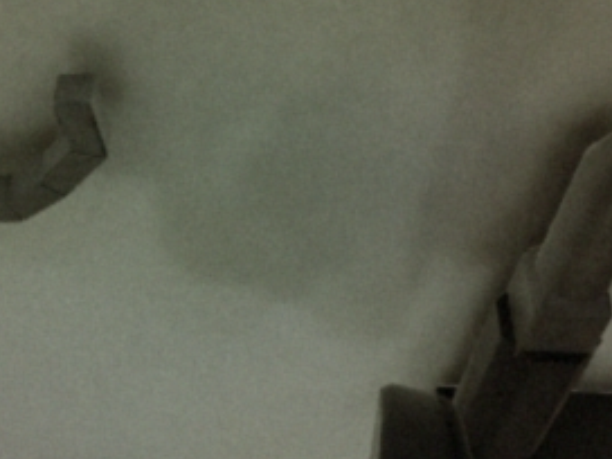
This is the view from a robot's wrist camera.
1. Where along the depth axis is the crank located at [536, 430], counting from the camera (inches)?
That's 5.1 in.
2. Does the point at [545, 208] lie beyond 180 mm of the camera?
no
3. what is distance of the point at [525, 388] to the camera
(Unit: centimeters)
12.2 cm from the camera.
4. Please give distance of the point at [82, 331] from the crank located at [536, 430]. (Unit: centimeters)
Best guess: 5.9 cm.
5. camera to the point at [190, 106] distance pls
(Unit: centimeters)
About 9.9 cm from the camera.
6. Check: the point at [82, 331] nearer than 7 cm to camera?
no
